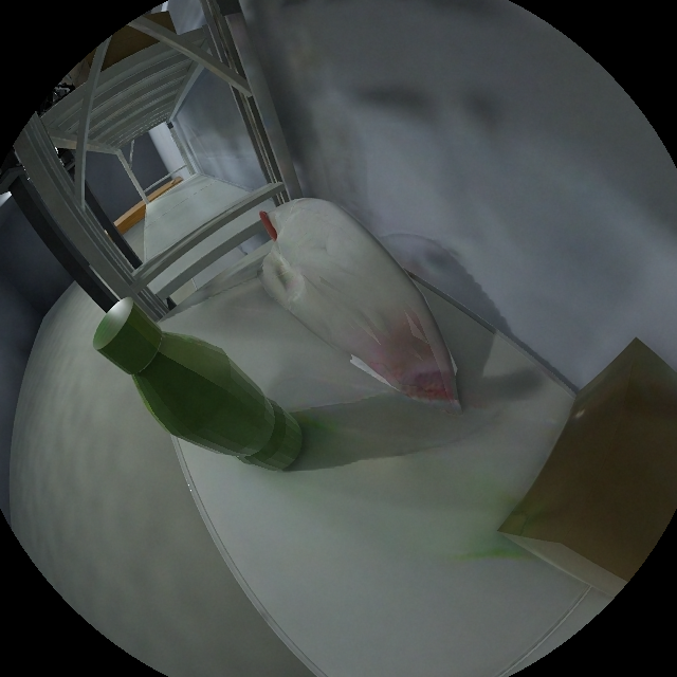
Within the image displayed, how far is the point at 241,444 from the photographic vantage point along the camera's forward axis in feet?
0.505

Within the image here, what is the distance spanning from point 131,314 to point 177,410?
5.3 centimetres

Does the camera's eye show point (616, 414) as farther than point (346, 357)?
No

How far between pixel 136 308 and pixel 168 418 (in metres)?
0.058

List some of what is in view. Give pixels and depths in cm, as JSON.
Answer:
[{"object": "white plastic bag", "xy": [343, 282], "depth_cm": 25.7}, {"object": "green drink bottle", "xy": [223, 409], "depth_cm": 12.9}]

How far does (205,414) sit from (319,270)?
0.193 metres

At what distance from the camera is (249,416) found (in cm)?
15.1

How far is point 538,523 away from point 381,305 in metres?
0.226

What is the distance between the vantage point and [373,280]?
9.18 inches

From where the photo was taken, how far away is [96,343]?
0.082 metres

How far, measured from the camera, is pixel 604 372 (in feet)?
0.503

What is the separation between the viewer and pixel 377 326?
0.249 m

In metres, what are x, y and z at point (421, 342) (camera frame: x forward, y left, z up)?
(0.226, -0.074, -0.003)

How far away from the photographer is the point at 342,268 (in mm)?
253

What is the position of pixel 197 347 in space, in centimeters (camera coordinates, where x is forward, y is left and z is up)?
(12.5, 7.5, -0.5)

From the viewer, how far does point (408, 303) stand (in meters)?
0.222

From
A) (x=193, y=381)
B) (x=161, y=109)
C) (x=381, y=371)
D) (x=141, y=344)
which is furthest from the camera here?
(x=161, y=109)

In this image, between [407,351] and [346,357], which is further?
[346,357]
